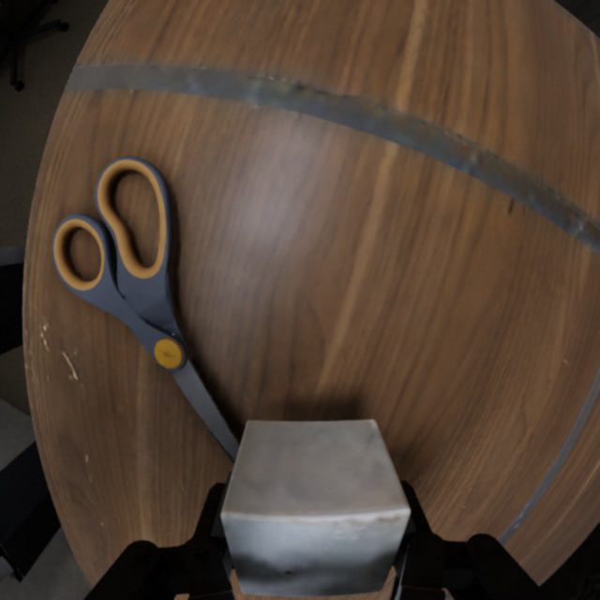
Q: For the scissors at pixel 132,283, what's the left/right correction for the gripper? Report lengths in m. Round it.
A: left by 0.09 m
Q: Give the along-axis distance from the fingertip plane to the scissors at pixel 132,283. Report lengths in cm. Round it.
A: 5 cm
